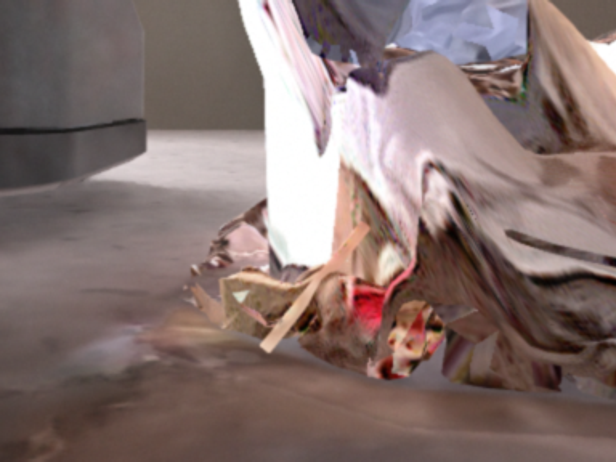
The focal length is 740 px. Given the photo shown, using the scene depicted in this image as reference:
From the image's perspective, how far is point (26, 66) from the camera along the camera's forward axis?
589 mm

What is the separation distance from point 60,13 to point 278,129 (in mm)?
251

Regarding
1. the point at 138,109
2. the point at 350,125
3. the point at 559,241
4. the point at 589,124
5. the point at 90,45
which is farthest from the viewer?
the point at 138,109

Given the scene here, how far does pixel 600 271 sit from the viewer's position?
0.37 meters

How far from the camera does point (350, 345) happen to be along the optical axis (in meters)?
0.37

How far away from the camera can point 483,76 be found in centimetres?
47.6

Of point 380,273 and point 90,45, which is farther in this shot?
point 90,45

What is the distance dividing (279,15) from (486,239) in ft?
0.67

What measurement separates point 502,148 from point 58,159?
1.259 ft

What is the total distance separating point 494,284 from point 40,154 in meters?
0.40

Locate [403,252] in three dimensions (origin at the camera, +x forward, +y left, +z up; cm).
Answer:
(39.4, -5.1, -1.2)

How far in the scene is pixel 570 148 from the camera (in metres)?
0.45

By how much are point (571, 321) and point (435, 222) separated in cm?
9.0

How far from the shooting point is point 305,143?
1.598 feet

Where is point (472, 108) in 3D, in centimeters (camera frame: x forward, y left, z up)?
(40.6, -9.0, 6.7)

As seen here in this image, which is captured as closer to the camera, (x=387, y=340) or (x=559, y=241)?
(x=387, y=340)

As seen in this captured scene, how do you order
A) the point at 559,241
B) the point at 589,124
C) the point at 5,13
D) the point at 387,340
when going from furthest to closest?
the point at 5,13
the point at 589,124
the point at 559,241
the point at 387,340

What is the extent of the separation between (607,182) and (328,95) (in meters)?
0.18

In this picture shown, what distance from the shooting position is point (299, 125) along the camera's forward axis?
485 millimetres

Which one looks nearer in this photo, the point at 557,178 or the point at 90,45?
the point at 557,178

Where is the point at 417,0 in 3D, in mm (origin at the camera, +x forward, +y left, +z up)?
(431, -64, 134)

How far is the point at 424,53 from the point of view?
16.00 inches

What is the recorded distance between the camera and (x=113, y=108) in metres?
0.81
